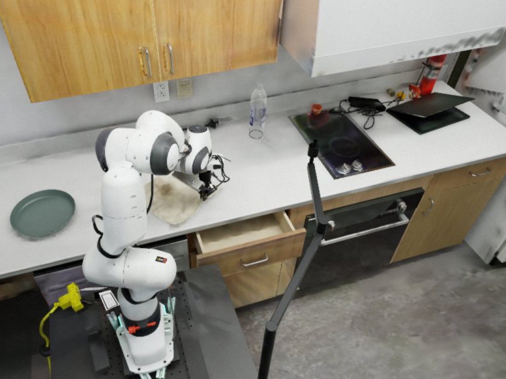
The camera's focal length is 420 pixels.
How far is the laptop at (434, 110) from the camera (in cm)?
204.5
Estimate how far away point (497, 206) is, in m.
2.352
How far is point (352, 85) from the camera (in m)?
2.232
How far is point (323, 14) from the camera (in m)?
1.255
